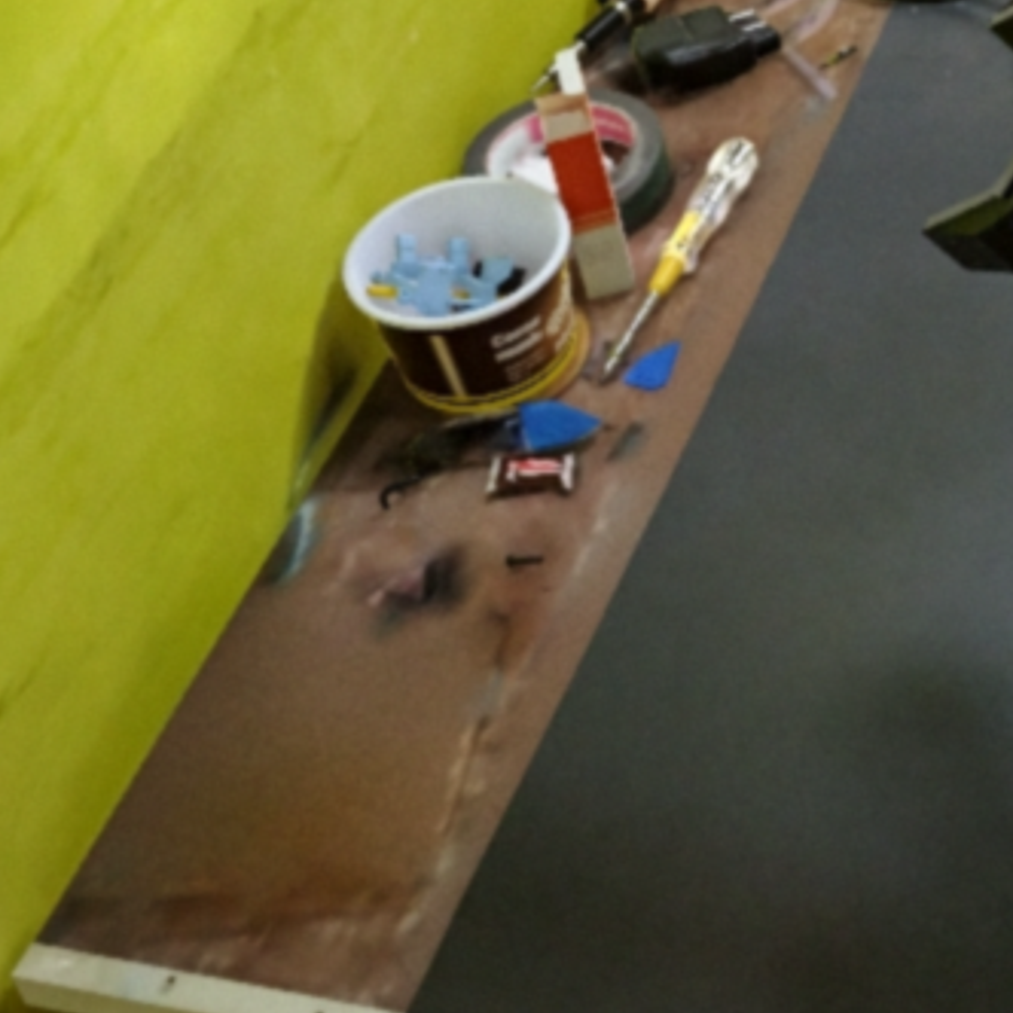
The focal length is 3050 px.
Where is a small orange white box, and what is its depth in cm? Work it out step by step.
Pixel: (602, 218)
Edges: (558, 91), (612, 292)
Size in pixels = √((612 − 558)² + (292 − 91)²) = 208 px
Physical size ≈ 10.6 cm
Depth = focal length × physical size / size in pixels = 3050 × 10.6 / 208 = 155.4 cm
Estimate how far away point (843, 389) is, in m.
1.442
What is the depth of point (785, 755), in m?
1.276
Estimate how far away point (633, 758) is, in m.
1.293
